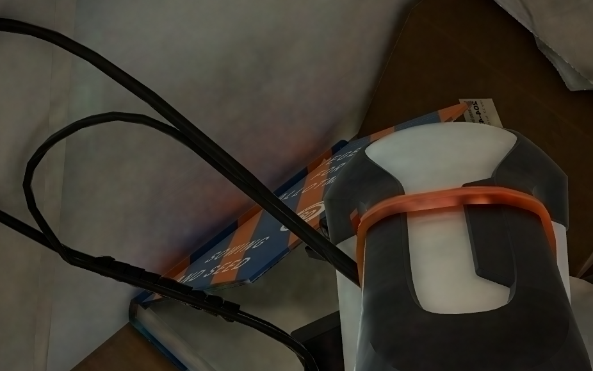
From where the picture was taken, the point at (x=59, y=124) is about 58 cm away.
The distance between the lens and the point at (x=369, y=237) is 40 cm.
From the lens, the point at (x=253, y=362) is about 84 cm away.
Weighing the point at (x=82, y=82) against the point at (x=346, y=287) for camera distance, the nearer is the point at (x=346, y=287).
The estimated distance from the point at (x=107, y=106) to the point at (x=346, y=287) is 22 cm.
